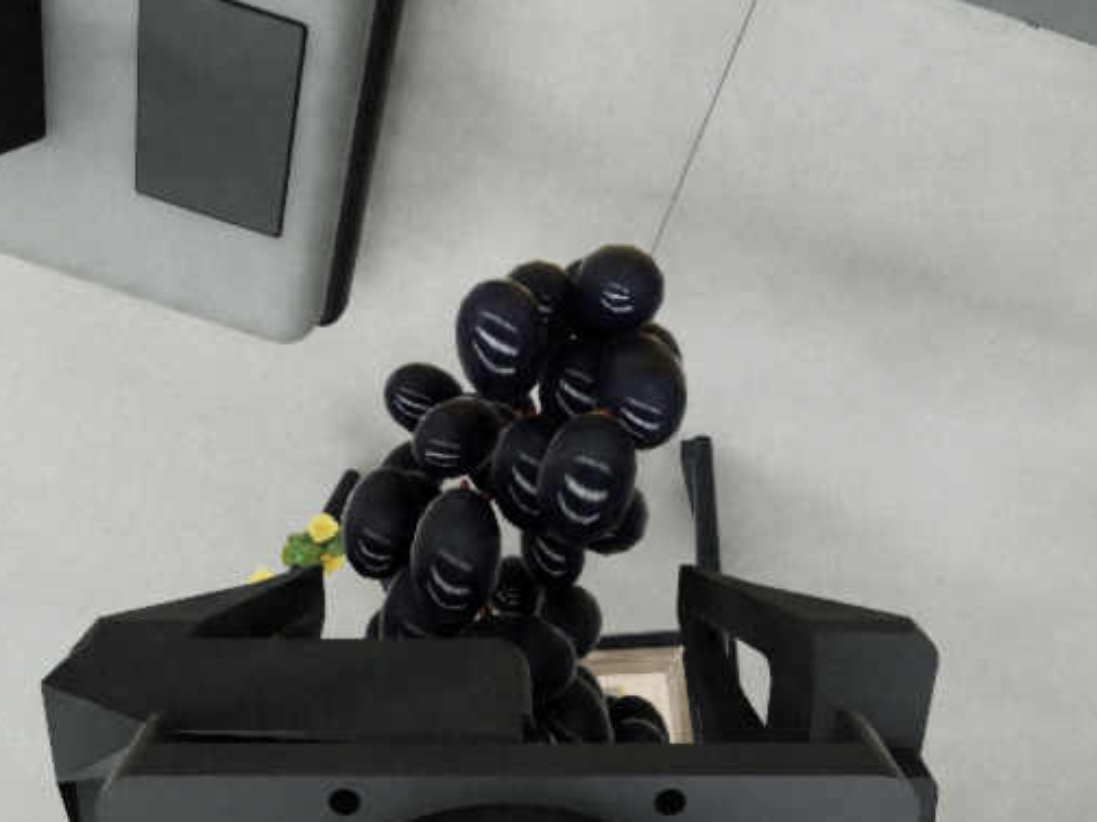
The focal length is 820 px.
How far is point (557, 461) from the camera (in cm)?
14.9
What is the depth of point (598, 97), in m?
0.873
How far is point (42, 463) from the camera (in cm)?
130.4
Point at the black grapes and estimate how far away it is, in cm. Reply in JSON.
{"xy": [546, 615], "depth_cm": 21.2}
